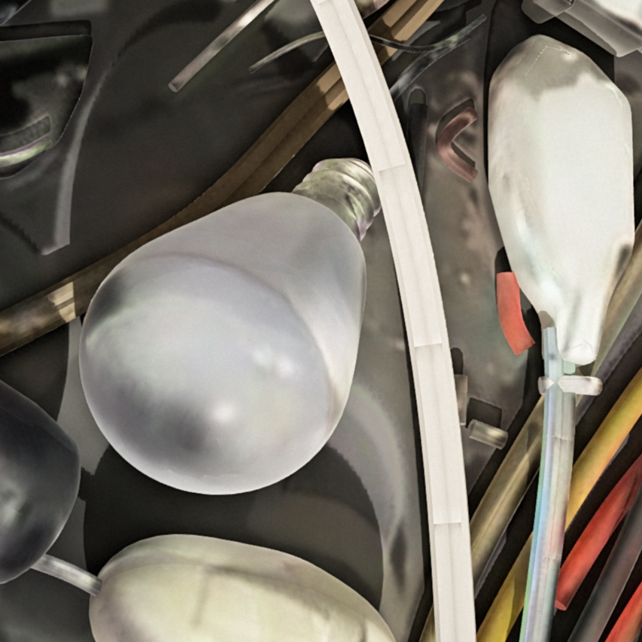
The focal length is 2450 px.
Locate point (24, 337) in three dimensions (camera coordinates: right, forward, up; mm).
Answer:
(-59, 485, -3)

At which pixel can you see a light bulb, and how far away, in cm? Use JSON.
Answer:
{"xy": [245, 283], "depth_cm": 45.9}

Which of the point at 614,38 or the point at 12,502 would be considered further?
the point at 614,38

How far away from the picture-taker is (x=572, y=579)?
20.46 inches

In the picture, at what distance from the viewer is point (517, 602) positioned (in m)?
0.51

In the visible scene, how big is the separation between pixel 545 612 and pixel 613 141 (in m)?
0.10

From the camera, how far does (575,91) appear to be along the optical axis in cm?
52.7

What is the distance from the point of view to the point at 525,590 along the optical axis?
20.24 inches

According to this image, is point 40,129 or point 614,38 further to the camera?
point 614,38

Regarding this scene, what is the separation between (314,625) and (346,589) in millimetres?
15

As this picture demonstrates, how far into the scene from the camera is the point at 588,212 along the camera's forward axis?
523mm

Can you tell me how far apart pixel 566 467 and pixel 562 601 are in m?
0.03

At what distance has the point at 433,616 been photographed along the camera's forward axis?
0.51 metres

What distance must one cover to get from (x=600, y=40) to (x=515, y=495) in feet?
0.34

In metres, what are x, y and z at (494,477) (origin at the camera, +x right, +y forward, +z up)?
(0.037, 0.520, -0.033)

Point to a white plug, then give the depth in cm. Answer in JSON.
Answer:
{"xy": [632, 1], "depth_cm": 53.6}

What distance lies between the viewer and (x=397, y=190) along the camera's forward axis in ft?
1.65

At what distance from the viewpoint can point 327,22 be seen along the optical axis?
0.50m
